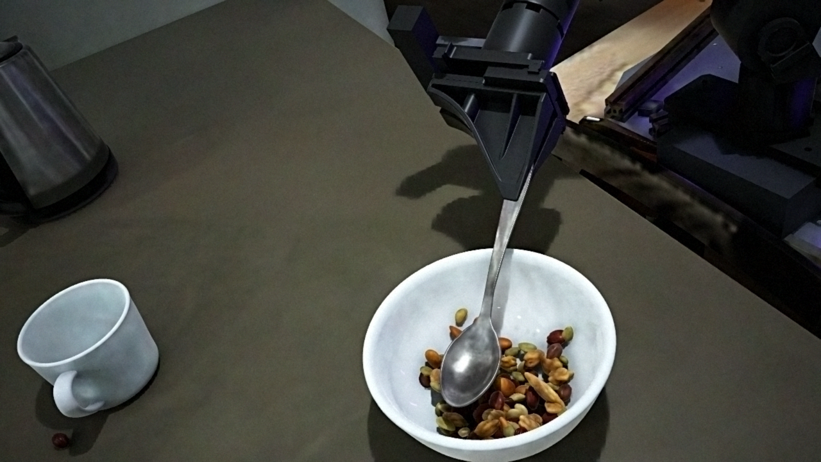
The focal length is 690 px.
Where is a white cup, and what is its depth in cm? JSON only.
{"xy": [104, 321], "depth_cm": 60.2}
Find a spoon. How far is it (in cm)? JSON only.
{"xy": [471, 371], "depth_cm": 46.1}
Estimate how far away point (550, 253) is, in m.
0.595
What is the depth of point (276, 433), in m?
0.516
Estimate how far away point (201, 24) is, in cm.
117.3
